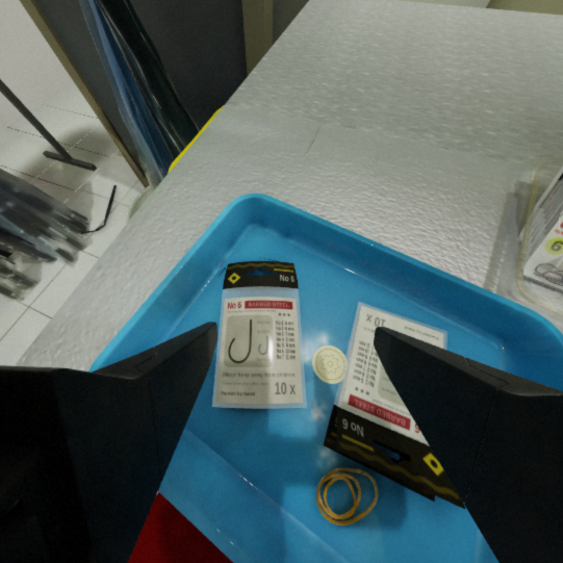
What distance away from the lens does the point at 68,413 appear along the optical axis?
0.034 metres

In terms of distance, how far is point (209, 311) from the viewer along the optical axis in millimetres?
181

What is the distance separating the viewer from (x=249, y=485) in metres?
0.143

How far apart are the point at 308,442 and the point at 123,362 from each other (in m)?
0.142

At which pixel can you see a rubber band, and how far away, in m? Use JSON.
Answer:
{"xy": [351, 511], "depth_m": 0.141}

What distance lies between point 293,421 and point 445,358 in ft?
0.393

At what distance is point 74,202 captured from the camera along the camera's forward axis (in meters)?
1.097

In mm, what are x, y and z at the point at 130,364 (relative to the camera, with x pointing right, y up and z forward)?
(-44, -23, 58)

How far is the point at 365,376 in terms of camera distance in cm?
16.9

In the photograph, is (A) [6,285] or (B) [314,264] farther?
(A) [6,285]

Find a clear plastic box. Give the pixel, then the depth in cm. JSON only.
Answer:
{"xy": [554, 162], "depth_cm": 24.9}

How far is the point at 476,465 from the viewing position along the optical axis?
0.065 m

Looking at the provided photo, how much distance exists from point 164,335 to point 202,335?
0.110 meters

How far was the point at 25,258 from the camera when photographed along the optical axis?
0.949 m

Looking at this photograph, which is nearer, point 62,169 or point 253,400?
point 253,400

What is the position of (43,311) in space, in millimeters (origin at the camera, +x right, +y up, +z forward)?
(-1100, -127, 866)

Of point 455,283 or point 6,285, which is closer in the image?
point 455,283

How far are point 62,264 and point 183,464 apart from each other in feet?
4.439

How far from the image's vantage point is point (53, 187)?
1126 mm
